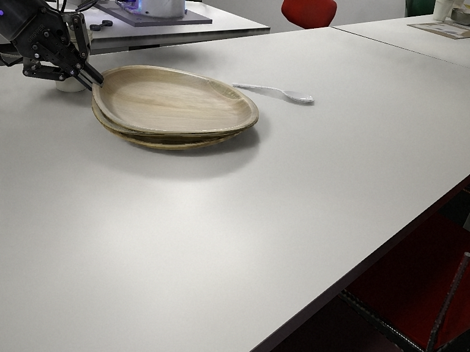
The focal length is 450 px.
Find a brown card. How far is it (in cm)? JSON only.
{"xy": [442, 28], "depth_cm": 181.6}
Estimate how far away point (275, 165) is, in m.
0.639
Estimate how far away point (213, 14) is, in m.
1.418
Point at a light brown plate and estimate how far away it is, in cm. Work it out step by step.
Location: (172, 107)
Opposite edges: (92, 93), (257, 110)
Size in pixels = sqrt((257 - 92)^2 + (110 - 93)^2) = 166 px
Physical size: about 25.4 cm
Depth = focal length * physical size / size in pixels = 450 * 25.4 / 166 = 68.9 cm
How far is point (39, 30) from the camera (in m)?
0.615
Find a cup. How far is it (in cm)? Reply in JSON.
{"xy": [447, 4], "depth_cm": 193.9}
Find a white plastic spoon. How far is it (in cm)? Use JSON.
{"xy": [302, 96], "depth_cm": 89.2}
